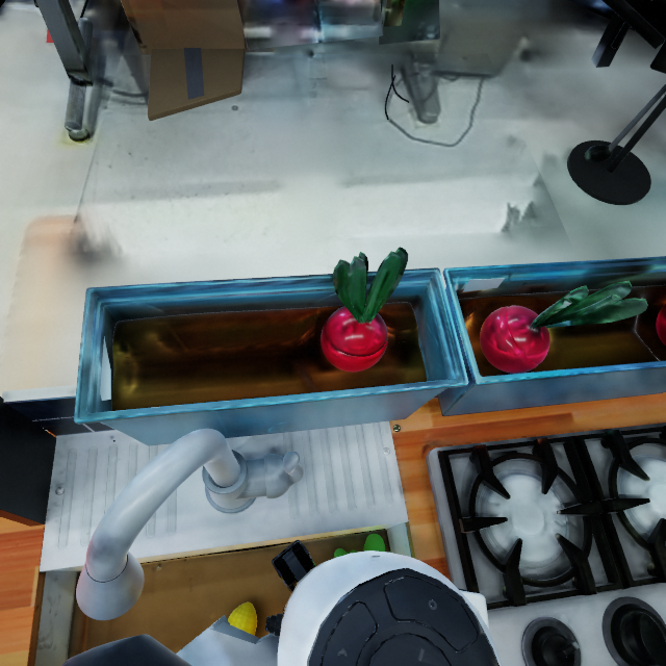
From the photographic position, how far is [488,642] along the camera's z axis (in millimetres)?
169

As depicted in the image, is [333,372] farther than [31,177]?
No

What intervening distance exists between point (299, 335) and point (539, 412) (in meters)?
0.30

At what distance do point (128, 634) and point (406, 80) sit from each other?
5.591 feet

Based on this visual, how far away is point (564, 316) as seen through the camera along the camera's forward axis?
339 mm

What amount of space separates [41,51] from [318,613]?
1.96 meters

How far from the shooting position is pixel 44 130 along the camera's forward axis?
1394mm

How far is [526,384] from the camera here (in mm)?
374

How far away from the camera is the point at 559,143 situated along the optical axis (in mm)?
1550

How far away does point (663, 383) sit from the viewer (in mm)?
436

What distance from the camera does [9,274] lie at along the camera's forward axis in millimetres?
1169

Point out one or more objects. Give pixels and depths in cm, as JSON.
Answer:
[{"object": "red radish", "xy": [518, 347], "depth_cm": 35.6}, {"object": "grey faucet", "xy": [112, 561], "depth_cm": 23.9}]

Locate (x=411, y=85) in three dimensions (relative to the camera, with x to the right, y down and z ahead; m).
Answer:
(0.267, -0.840, 1.622)

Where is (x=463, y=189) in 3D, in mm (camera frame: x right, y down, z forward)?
(389, -426, 1421)

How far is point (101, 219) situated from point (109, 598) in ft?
3.94

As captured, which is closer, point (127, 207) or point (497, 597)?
point (497, 597)

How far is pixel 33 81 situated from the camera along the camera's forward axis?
1483 millimetres

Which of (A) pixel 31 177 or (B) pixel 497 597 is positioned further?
(A) pixel 31 177
